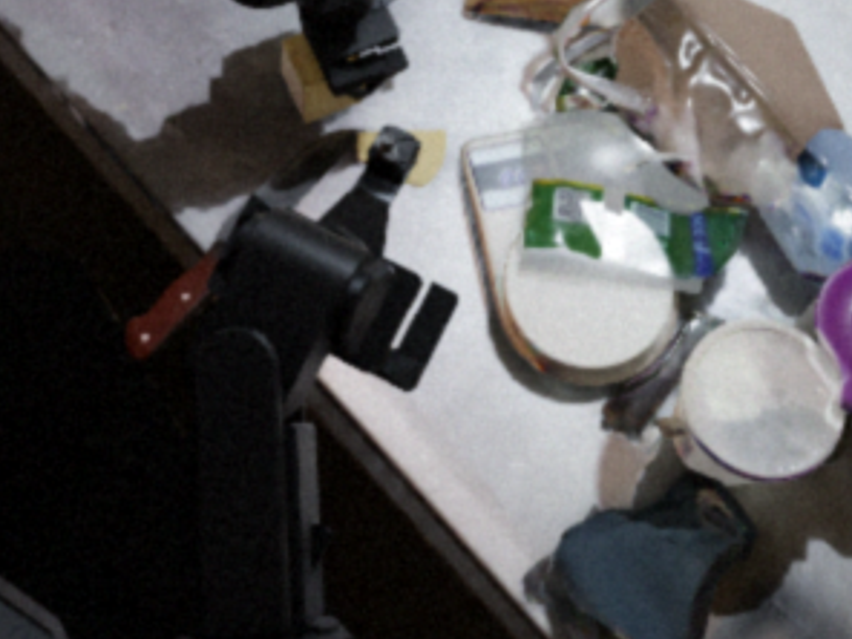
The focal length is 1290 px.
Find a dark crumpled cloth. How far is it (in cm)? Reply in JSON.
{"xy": [706, 536], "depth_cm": 97.3}
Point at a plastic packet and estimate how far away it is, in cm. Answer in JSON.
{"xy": [582, 200], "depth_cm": 108.1}
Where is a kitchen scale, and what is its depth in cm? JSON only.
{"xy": [574, 312], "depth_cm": 104.6}
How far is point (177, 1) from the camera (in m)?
1.177
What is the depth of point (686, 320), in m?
1.073
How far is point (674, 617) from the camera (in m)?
0.961
